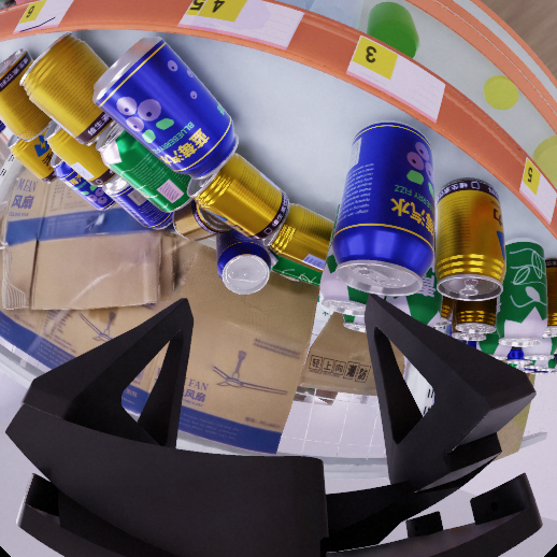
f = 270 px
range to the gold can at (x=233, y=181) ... 8.9 inches
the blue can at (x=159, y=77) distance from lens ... 4.9 inches
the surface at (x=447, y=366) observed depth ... 2.1 inches
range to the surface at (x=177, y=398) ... 3.8 inches
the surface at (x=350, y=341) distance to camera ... 16.1 inches
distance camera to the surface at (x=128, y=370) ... 2.6 inches
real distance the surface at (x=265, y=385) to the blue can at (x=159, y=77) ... 14.2 inches
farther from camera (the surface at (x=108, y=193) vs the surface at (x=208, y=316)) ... the surface at (x=208, y=316)
